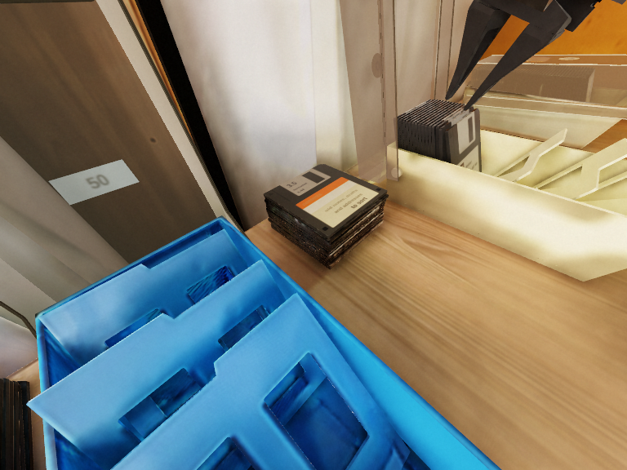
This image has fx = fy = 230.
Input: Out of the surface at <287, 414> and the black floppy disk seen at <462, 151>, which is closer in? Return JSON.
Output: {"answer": "surface at <287, 414>"}
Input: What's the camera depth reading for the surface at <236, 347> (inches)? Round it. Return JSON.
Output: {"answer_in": 4}
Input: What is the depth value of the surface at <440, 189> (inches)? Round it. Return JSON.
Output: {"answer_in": 10}
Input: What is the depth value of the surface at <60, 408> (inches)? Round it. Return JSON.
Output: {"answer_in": 3}
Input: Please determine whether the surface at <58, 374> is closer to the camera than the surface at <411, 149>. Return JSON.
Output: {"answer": true}
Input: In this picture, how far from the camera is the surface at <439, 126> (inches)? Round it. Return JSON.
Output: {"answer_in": 9}
